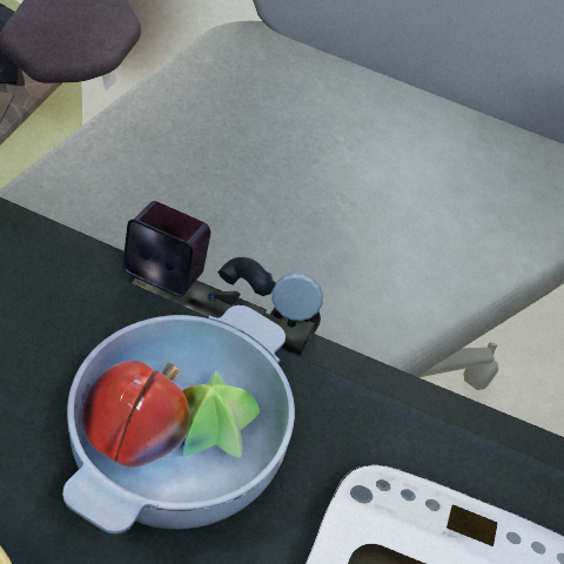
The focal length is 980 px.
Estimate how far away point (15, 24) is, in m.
1.033
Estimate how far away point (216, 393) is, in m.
0.525
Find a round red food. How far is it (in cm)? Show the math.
Pixel: (123, 409)
Edge pixels: (82, 427), (186, 400)
Size in pixels = √((186 - 82)² + (427 - 400)²) = 107 px
True size ≈ 5.5 cm
Depth = focal length × true size / size in pixels = 980 × 5.5 / 107 = 50.4 cm
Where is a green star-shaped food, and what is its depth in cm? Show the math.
Pixel: (213, 416)
Edge pixels: (218, 447), (222, 374)
Size in pixels = √((222 - 218)² + (447 - 374)²) = 73 px
True size ≈ 4.3 cm
Depth = focal length × true size / size in pixels = 980 × 4.3 / 73 = 57.7 cm
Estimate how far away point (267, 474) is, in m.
0.506
